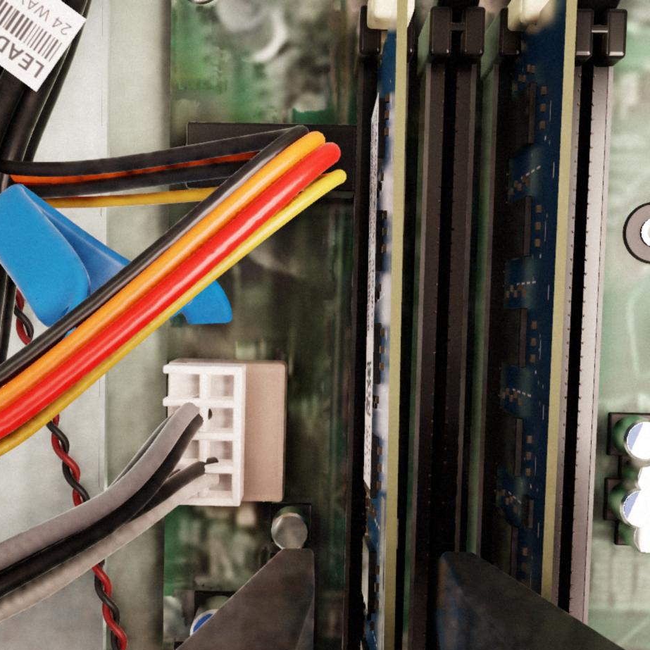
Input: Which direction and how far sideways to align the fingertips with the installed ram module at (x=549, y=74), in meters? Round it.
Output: right by 0.02
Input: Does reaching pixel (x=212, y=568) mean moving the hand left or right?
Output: left
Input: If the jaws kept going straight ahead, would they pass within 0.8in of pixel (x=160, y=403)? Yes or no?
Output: No
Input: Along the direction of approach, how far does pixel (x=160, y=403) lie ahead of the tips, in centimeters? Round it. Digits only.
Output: 4
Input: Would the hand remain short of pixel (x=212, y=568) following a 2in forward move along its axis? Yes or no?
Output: No
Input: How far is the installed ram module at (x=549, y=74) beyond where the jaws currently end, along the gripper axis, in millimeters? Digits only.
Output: 15
